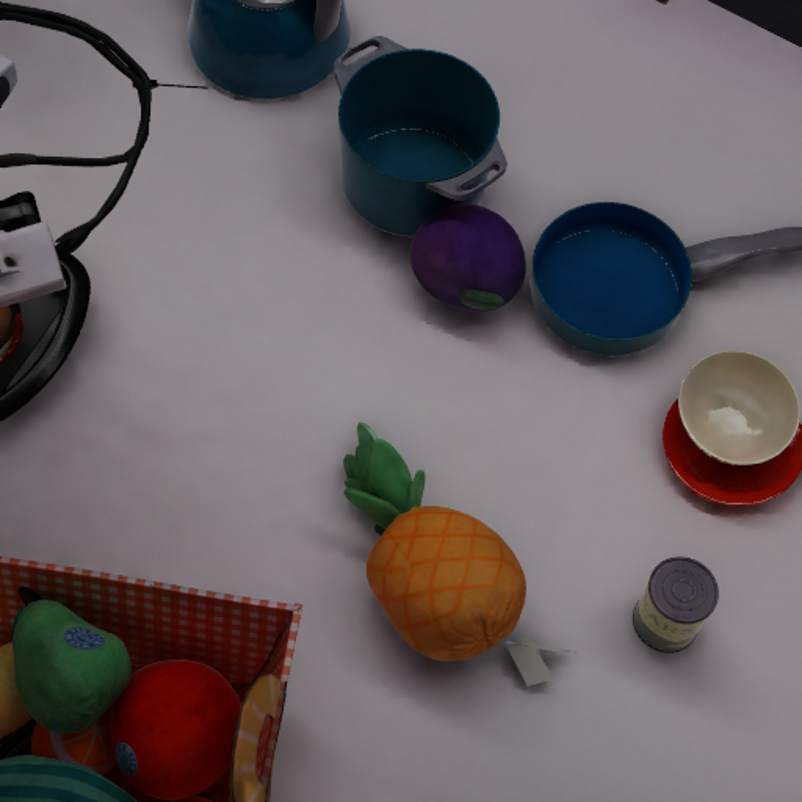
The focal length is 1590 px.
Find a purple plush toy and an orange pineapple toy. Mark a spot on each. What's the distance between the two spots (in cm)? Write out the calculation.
Purple plush toy: at (476, 271), depth ~ 108.9 cm
Orange pineapple toy: at (422, 583), depth ~ 96.1 cm
Gap in the image plane ~ 20.2 cm
Depth gap = 108.9 - 96.1 = 12.8 cm
Straight-line distance = sqrt(gap in the image plane**2 + depth gap**2) = sqrt(20.2**2 + 12.8**2) = 23.9 cm
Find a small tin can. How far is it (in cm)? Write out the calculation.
Position in the image: (672, 597)
Edges: (643, 589), (705, 620)
Apparent span = sqrt((705 - 643)**2 + (620 - 589)**2) = 69 px
True span ~ 4.4 cm
Distance from the camera = focal length * true span / apparent span = 1590 * 4.4 / 69 = 101.4 cm
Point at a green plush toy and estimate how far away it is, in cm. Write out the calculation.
Position in the image: (66, 647)
Edges: (11, 641), (114, 701)
Apparent span = sqrt((114 - 11)**2 + (701 - 641)**2) = 119 px
True span ~ 7.0 cm
Distance from the camera = focal length * true span / apparent span = 1590 * 7.0 / 119 = 93.5 cm
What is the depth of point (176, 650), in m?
0.977
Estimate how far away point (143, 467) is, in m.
1.072
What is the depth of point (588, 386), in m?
1.112
